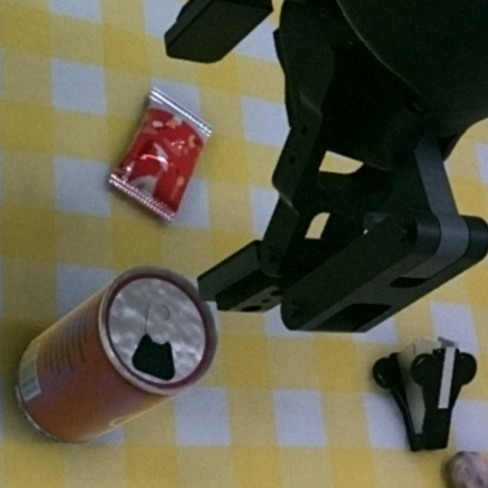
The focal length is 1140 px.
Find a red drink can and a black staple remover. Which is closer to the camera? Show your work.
Red drink can: at (100, 386), depth: about 42.9 cm
Black staple remover: at (419, 373), depth: about 56.0 cm
Depths: 42.9 < 56.0
Answer: red drink can
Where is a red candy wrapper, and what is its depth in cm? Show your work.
Location: (157, 147)
Edges: (132, 141), (193, 170)
Apparent size = sqrt((193 - 132)^2 + (170 - 141)^2) = 68 px
True size: about 3.3 cm
Distance = focal length * true size / apparent size = 1140 * 3.3 / 68 = 55.3 cm
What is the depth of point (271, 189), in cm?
60.4
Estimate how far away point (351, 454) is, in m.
0.560
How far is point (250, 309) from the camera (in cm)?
35.4
